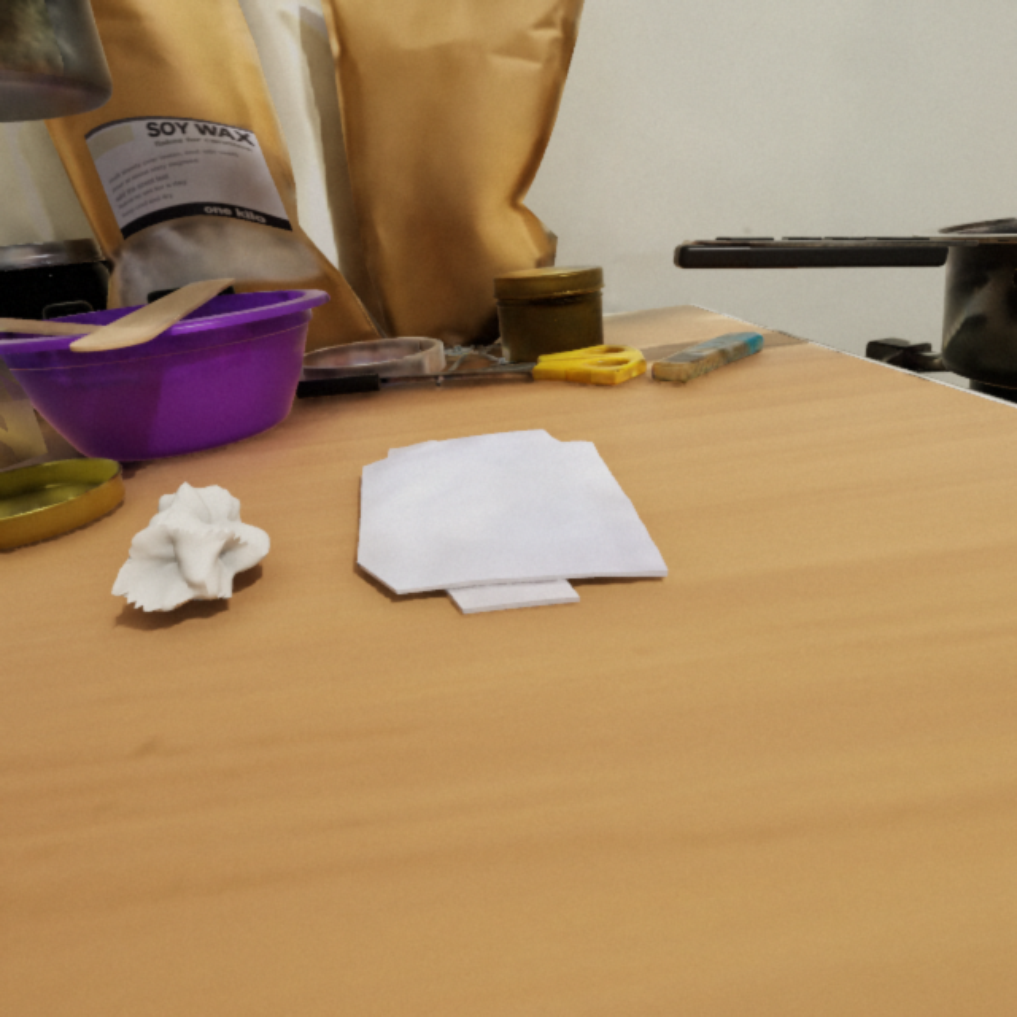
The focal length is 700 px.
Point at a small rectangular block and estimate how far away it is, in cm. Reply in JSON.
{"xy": [688, 369], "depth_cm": 33.7}
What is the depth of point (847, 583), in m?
0.158
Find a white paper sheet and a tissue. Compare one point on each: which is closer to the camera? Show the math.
White paper sheet: at (544, 499), depth: about 21.2 cm
Tissue: at (169, 547), depth: about 16.8 cm
Comparison: 16.8 < 21.2
Closer: tissue
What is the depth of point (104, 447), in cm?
30.2
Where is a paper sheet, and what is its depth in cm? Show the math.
Position in the image: (488, 601)
Edges: (453, 601), (573, 588)
Span in the image = sqrt((573 - 453)^2 + (601 - 588)^2) = 121 px
Real span: about 2.8 cm
Depth = focal length * real span / span in the image = 700 * 2.8 / 121 = 16.2 cm
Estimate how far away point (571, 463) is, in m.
0.243
